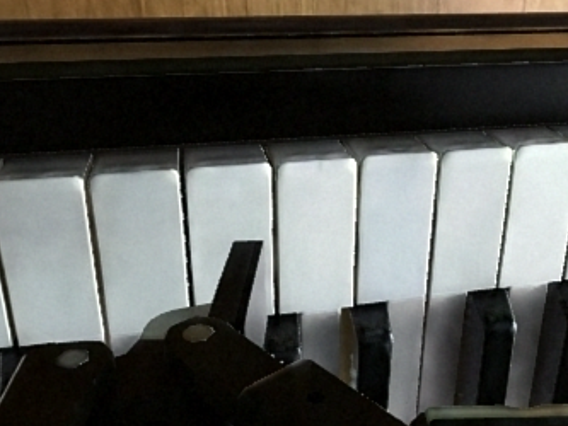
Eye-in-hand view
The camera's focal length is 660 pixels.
What's the range from the camera to point (34, 92)?
Answer:
180 mm.
Depth of point (91, 104) from the viewer?
Answer:
It's 184 mm away.
What distance separates point (425, 111) from the camera?
Answer:
It's 199 mm away.
